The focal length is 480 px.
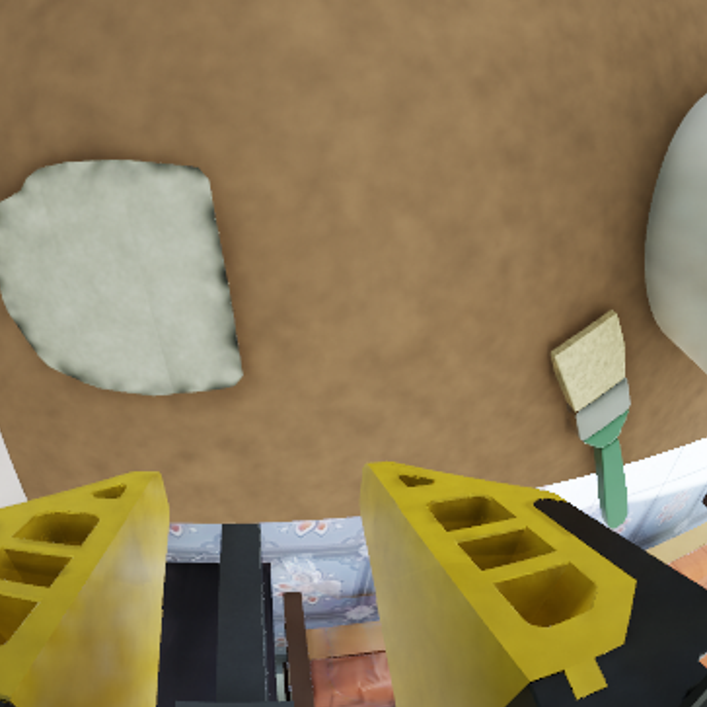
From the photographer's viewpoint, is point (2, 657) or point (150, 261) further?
point (150, 261)

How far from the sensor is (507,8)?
15.9 centimetres

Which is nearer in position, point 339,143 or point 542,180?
point 339,143

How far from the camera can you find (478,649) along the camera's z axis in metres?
0.05

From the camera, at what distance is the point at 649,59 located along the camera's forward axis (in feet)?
0.59

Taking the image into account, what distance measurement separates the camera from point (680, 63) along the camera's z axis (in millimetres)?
184

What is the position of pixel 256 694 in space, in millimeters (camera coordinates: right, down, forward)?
(-70, 300, 345)

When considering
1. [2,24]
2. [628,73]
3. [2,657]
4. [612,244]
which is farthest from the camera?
[612,244]

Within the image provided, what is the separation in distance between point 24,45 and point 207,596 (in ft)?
4.56

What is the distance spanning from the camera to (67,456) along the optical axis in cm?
22.4

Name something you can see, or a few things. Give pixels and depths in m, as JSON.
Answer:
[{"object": "paint brush", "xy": [581, 380], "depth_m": 0.249}, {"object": "off-white irregular sheet", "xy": [117, 226], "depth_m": 0.169}]

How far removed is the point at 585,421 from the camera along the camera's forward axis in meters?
0.27

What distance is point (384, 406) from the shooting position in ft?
0.79

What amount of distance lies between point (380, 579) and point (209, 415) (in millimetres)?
159

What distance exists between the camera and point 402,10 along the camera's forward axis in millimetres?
153

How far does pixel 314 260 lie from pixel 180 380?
0.08m

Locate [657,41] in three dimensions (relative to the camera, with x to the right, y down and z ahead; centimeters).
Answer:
(16.3, -14.6, 17.6)

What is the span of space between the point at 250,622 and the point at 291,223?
1.282 ft
